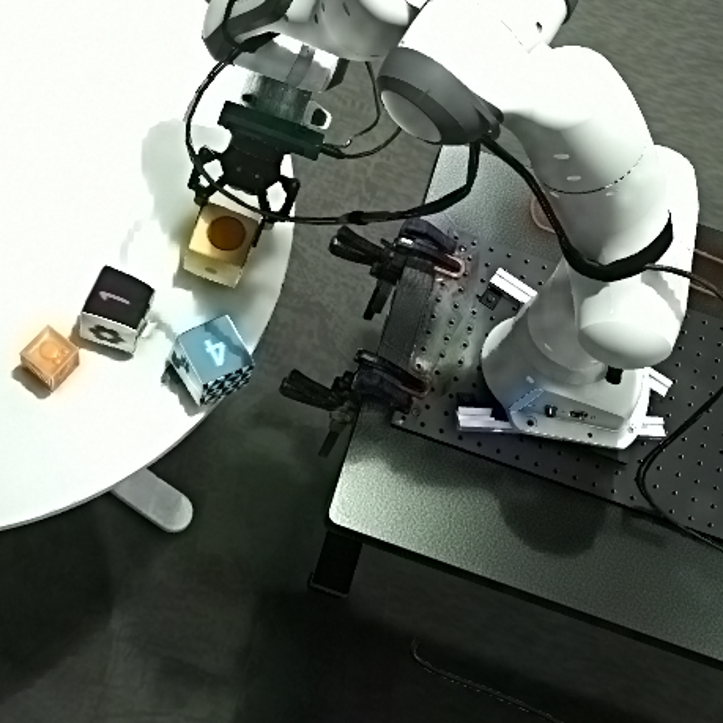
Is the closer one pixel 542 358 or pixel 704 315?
pixel 542 358

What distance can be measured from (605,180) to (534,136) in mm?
80

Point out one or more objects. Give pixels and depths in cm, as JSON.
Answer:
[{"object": "multicolour cube", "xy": [219, 259], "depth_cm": 155.2}, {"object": "blue-topped patterned cube", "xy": [194, 358], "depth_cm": 150.9}]

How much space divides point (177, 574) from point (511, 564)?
0.872 m

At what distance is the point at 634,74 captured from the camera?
9.371ft

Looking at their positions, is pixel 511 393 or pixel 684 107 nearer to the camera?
pixel 511 393

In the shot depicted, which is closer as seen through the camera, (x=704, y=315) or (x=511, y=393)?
(x=511, y=393)

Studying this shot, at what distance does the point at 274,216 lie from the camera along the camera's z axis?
1311 mm

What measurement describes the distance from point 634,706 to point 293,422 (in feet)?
2.629

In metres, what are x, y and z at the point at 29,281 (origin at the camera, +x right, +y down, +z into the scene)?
(-0.446, -0.108, 1.588)

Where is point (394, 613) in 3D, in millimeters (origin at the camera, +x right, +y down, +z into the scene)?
(57, 458, 2268)

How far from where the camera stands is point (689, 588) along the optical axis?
1564 millimetres

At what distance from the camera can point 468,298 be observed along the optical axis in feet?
5.396

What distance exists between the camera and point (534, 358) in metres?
1.473

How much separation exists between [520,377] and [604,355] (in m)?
0.275

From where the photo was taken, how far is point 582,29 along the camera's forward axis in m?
2.884

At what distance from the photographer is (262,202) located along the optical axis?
1563 millimetres

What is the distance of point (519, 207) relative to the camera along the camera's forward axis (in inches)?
68.01
